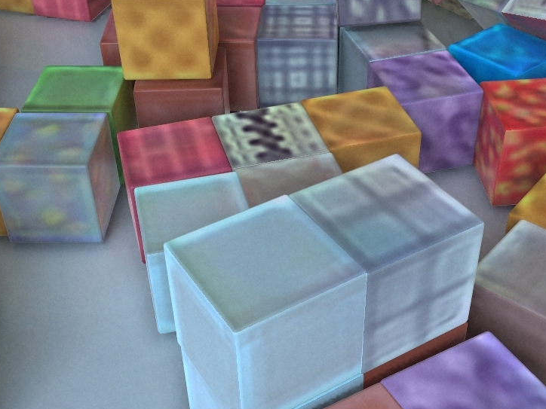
Estimate the distance between the camera and the spot at pixel <519, 60>. No need to be exact.
Answer:
0.19 m.
Guess how far the yellow block near <179, 47> is from the lens. No need to be exact.
Answer:
Its depth is about 0.18 m.
What's the z-distance of the spot at pixel <350, 18> from the camera? No need to be exact.
Answer:
Close to 0.20 m.
Depth of the spot at pixel <409, 137> from the viewer? No need to be exact.
Answer:
Roughly 0.17 m from the viewpoint.
Work out how far the spot at pixel <144, 225> is from the camera's viewpoint. No need to be exact.
Answer:
It's roughly 0.14 m from the lens.
Given the spot at pixel <501, 85> and the spot at pixel <357, 312>, return the one farther from the camera.
Answer:
The spot at pixel <501, 85> is farther.
Find the distance between the spot at pixel <99, 166> and the camera. No need to be exact.
Answer:
Estimated at 0.17 m.
Estimate the true distance between the yellow block near <179, 47> and the spot at pixel <350, 18>. No need to be exact.
Answer:
I'd say 0.04 m.
